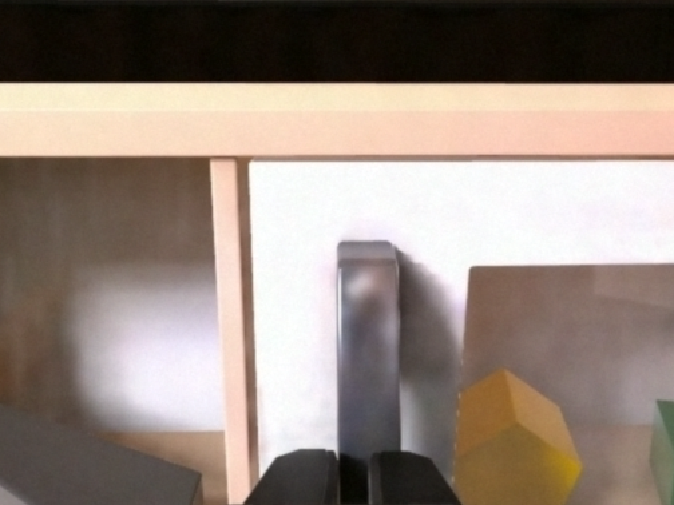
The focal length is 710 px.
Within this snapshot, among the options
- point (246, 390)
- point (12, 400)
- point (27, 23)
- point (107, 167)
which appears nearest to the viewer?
point (246, 390)

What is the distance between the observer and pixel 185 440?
0.281m

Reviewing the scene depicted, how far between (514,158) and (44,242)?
0.605 feet

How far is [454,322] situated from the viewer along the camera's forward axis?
16.3cm

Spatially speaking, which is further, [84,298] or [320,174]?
[84,298]

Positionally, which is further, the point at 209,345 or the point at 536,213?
the point at 209,345

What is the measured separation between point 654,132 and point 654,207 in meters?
0.017

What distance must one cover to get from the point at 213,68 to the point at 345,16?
0.192 metres

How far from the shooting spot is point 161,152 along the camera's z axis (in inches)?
6.00

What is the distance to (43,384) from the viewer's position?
0.927 ft

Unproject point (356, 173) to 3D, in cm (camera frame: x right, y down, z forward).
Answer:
(0.4, -1.7, 15.4)

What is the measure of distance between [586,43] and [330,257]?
3.074 feet

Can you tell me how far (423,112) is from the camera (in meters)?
0.150

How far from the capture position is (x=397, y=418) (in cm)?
14.0

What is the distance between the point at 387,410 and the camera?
0.457ft

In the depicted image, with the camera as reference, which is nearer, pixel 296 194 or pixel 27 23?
pixel 296 194

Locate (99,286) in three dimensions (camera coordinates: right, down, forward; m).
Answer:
(-0.089, 0.013, 0.272)

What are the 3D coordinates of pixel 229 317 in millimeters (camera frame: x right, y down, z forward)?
(-25, 15, 165)

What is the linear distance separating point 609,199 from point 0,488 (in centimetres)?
17.0

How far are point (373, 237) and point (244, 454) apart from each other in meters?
0.063

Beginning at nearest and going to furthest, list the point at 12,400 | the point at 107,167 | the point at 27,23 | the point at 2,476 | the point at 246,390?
the point at 246,390 < the point at 2,476 < the point at 107,167 < the point at 12,400 < the point at 27,23

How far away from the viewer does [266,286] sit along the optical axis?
0.529 feet

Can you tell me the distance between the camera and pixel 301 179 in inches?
6.09
